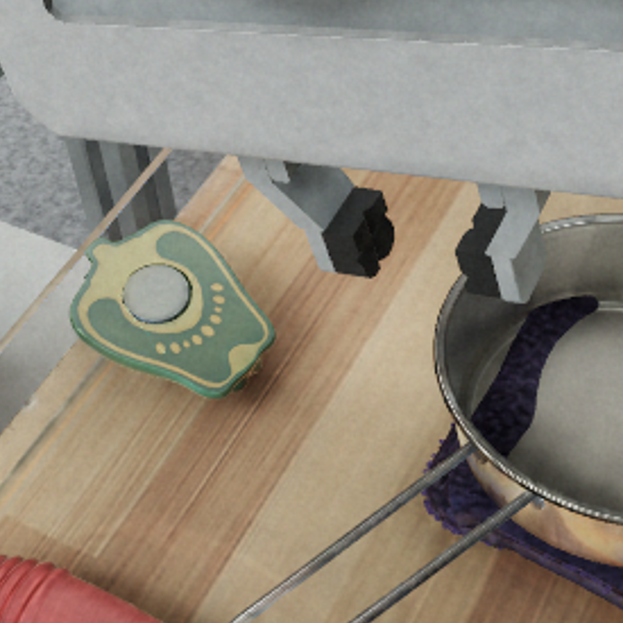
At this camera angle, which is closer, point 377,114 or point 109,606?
point 377,114

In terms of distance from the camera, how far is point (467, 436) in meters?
0.297

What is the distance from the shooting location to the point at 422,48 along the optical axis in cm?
24.8

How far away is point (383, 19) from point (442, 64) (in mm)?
15

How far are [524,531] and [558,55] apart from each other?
12.8 cm

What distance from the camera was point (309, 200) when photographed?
1.051 feet

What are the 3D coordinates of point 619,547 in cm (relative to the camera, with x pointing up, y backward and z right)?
(-5.2, -29.4, 6.9)

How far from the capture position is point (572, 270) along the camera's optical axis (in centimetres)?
35.2

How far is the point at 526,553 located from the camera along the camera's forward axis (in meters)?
0.317

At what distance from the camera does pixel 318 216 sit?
32.1 centimetres

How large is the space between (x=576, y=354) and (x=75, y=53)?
0.155m

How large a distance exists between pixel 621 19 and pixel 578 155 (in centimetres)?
3.3

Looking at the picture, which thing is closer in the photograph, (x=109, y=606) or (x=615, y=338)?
(x=109, y=606)

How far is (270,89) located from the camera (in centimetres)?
27.7

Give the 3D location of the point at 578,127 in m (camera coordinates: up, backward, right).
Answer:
(0.036, -0.244, 0.052)

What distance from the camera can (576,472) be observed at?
1.056 feet
